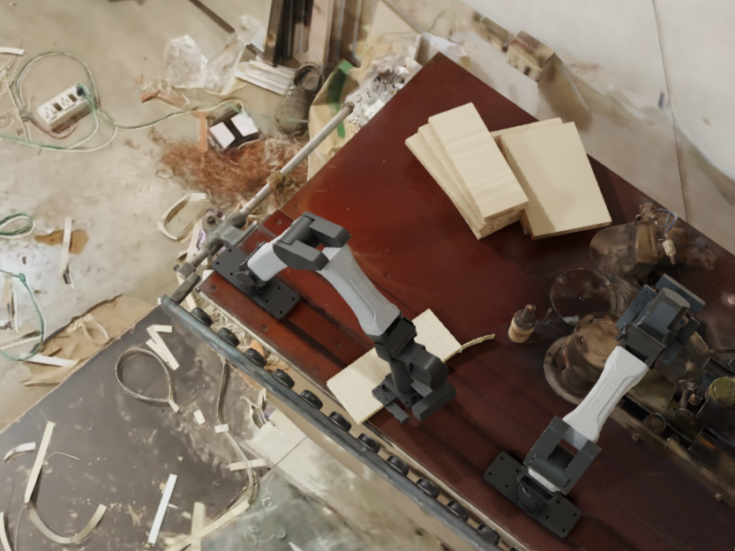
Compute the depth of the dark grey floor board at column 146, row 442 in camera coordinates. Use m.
3.17
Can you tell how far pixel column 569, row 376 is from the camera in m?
2.29
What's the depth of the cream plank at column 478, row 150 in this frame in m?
2.43
